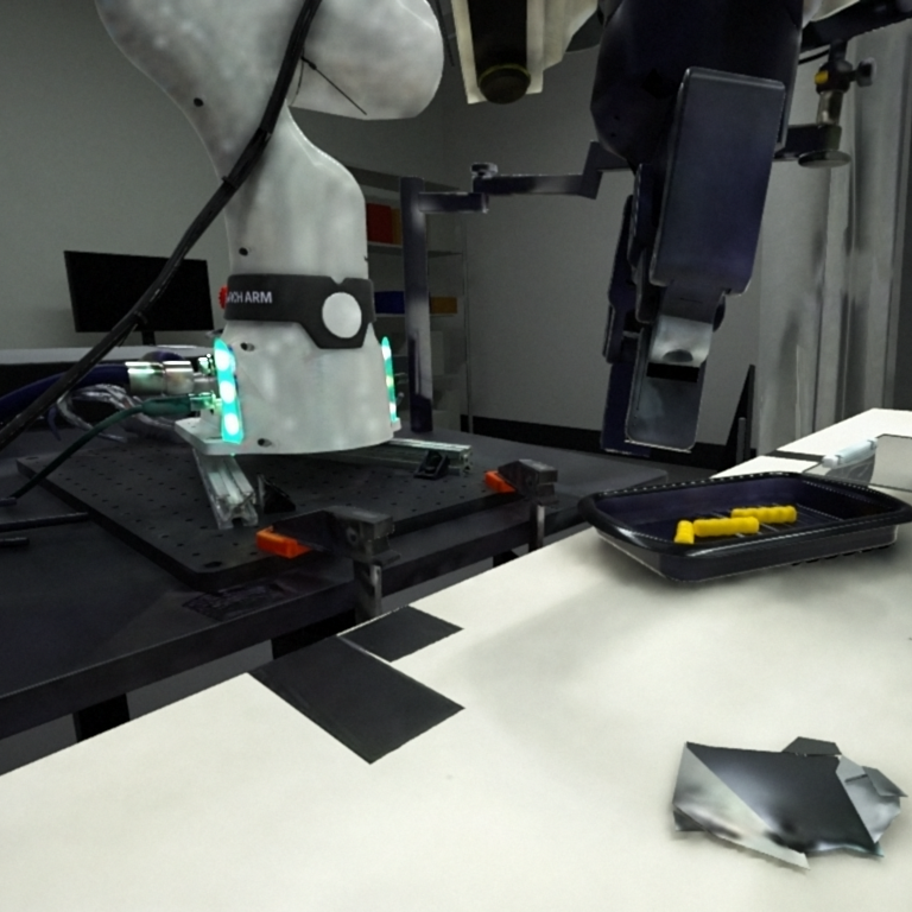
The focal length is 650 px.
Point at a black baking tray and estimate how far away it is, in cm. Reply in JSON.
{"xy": [818, 513], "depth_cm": 57.3}
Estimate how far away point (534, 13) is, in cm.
25.3
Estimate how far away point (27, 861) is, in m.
0.21
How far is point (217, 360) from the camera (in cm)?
51.8
